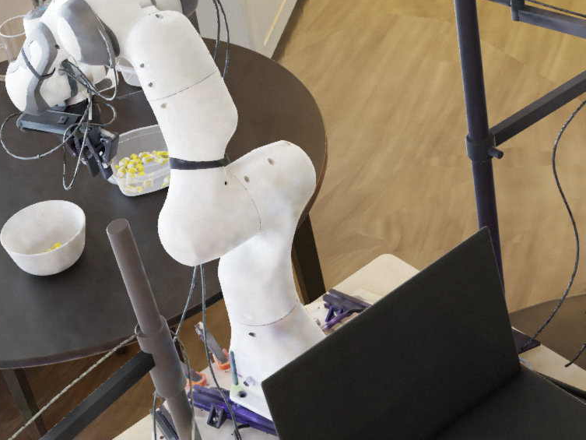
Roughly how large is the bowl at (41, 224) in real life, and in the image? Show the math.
Physical span ≈ 15.3 cm
Edges: (10, 256), (85, 218)
Span in pixels = √((85 - 10)² + (256 - 218)²) = 84 px
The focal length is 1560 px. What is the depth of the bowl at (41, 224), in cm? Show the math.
Distance from the camera = focal length · physical span / span in pixels = 1560 · 15.3 / 84 = 284.1 cm
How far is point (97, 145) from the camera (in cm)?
282.8
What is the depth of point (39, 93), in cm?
258.1
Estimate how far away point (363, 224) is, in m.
3.980
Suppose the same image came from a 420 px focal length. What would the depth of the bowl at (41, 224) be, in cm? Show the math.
Distance from the camera = focal length · physical span / span in pixels = 420 · 15.3 / 84 = 76.5 cm
